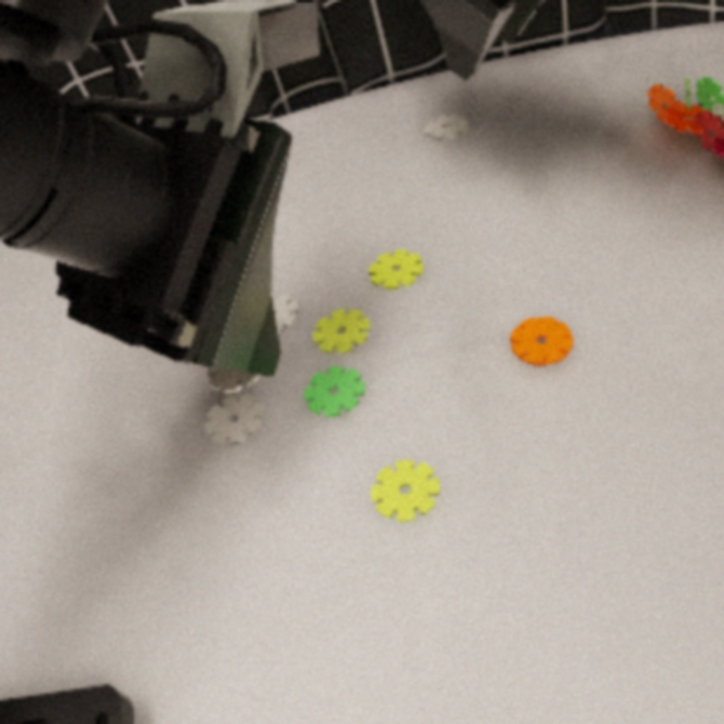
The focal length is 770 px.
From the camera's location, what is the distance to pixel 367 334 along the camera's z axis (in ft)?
1.361

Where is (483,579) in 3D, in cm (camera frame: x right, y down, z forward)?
(5.1, 9.1, 31.0)

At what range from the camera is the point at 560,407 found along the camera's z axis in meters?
0.358

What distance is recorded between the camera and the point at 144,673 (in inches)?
12.38

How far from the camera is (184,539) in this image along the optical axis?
0.357 metres

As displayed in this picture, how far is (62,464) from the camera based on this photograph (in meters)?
0.409

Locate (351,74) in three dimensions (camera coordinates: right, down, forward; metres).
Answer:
(-0.009, -0.233, 0.593)

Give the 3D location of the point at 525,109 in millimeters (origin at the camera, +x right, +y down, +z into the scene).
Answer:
(117, -187, 533)

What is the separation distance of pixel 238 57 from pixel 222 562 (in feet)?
0.723

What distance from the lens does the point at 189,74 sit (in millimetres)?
287

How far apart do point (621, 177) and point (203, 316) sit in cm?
30.1

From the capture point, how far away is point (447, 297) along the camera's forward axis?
422mm

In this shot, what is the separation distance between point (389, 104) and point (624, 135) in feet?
0.599

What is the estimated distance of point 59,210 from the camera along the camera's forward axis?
0.239 metres

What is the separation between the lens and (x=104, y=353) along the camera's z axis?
460mm
